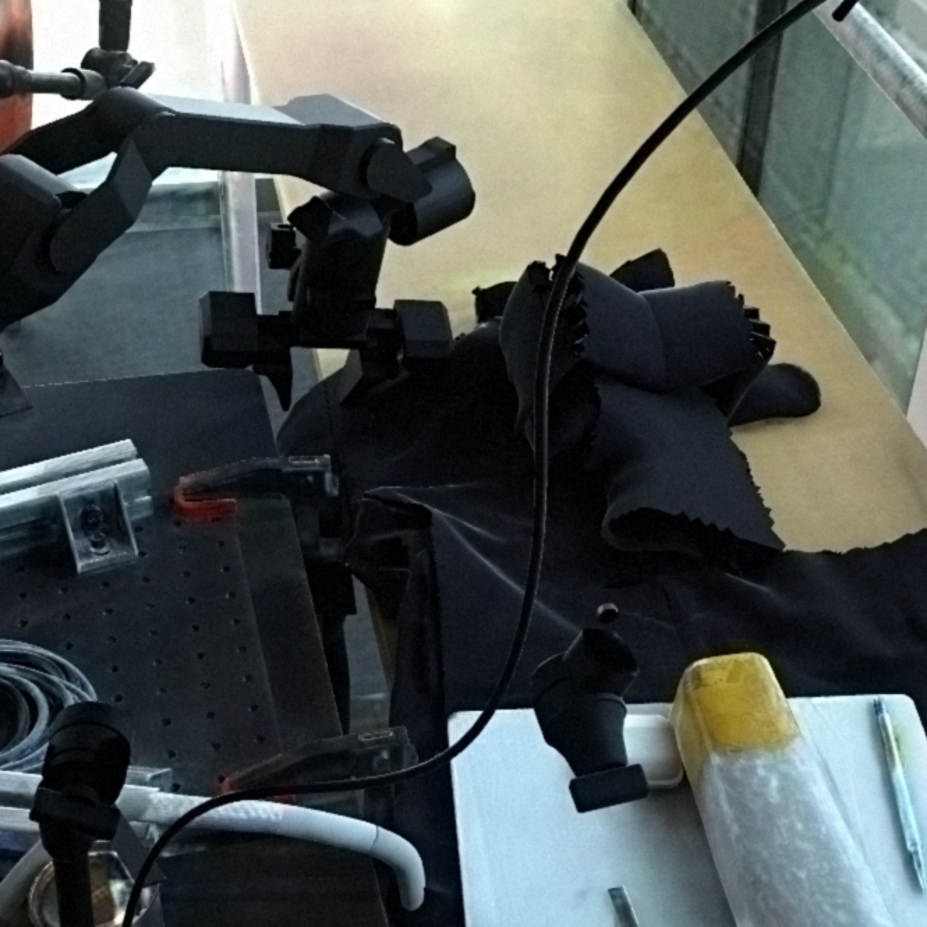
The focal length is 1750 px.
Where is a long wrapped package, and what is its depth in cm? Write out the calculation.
Location: (775, 863)
Endpoints: (705, 833), (825, 780)
Size in pixels = √((825 − 705)² + (833 − 780)²) = 131 px
True size ≈ 7.5 cm
Distance from the camera = focal length × true size / size in pixels = 1750 × 7.5 / 131 = 100.2 cm
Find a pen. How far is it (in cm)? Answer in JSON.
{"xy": [902, 793], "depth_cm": 104.7}
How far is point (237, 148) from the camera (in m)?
1.10
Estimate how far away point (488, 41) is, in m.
1.96
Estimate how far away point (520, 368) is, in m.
1.29
